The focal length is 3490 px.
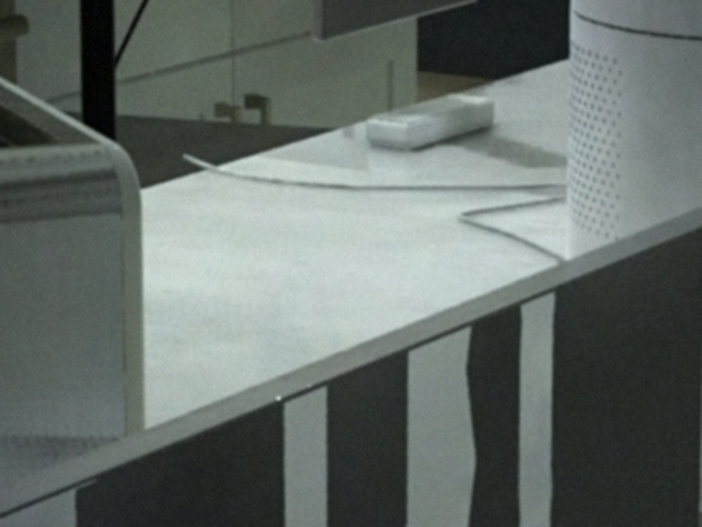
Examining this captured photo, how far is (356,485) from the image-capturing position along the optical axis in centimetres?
136.6

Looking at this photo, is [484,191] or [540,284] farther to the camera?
[484,191]

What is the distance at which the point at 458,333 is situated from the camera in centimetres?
145.7

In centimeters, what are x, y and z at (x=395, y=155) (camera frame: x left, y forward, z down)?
(-3.2, 248.3, -7.7)

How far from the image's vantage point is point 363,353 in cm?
137.5

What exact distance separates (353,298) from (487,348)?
64.5 cm

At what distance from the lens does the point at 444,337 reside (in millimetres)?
1448

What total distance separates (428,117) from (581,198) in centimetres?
49.9

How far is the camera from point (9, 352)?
1557 millimetres

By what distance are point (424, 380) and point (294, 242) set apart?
787mm

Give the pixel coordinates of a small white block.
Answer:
[437, 120]

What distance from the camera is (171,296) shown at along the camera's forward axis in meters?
2.08

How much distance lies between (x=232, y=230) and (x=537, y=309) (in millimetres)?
760

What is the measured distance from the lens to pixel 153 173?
335.9 centimetres

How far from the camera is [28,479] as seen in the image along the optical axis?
1214 mm

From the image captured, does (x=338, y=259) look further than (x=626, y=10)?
Yes

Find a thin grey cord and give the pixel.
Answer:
[499,231]

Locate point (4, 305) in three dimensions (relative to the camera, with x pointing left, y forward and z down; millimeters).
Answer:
(154, 1552, 19)

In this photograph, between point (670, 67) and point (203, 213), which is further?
point (203, 213)
